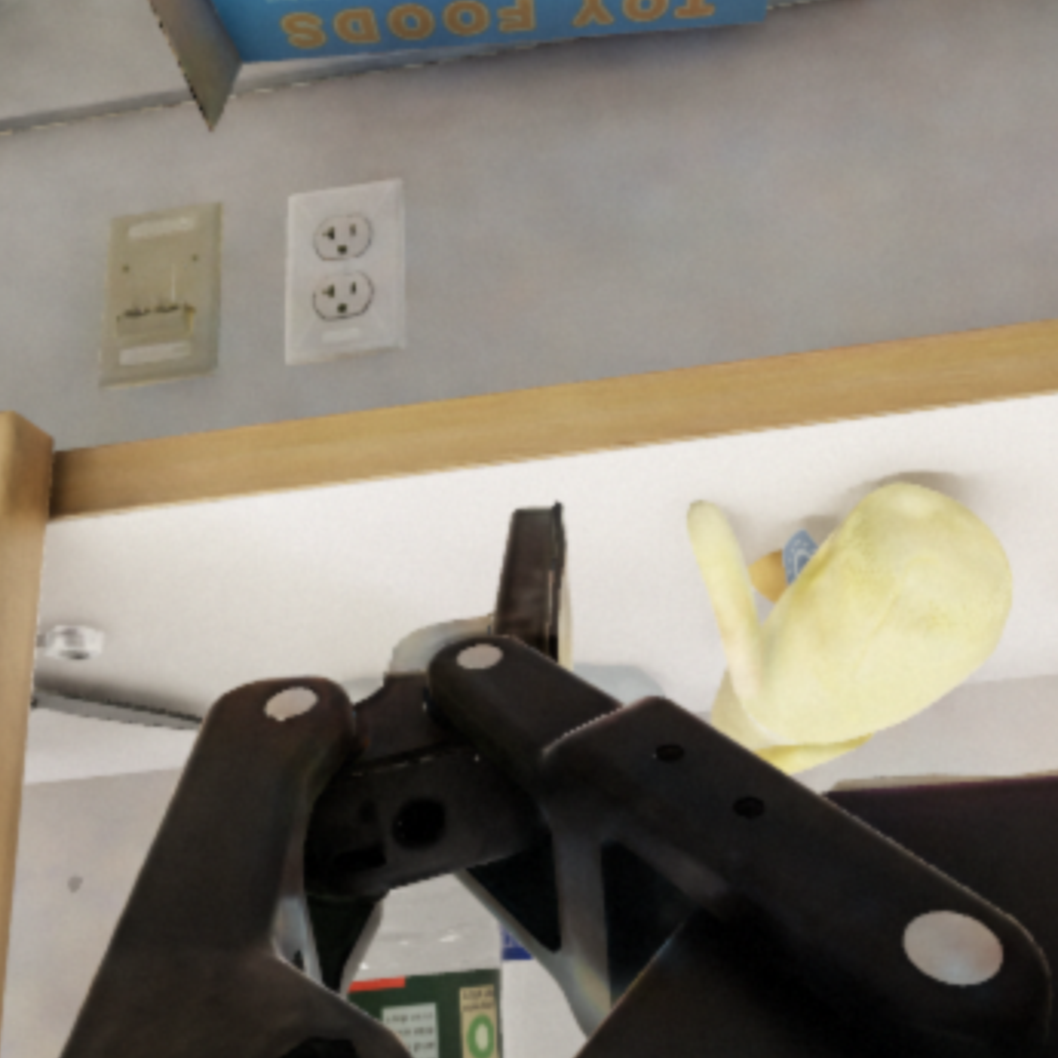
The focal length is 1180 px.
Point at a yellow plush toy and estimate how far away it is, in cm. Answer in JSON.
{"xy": [918, 593], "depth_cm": 26.5}
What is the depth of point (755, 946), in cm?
8.2
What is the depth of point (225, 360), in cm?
67.2
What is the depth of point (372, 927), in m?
0.119
